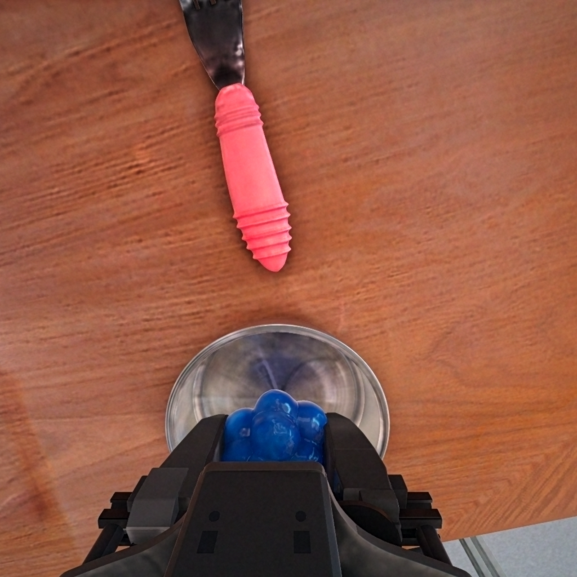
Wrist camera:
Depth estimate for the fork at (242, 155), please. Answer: It's 133 mm away.
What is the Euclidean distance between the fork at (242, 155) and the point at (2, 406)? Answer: roughly 182 mm
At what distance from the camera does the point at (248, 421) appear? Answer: I'd say 130 mm.
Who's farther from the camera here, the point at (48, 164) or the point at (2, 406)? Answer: The point at (2, 406).
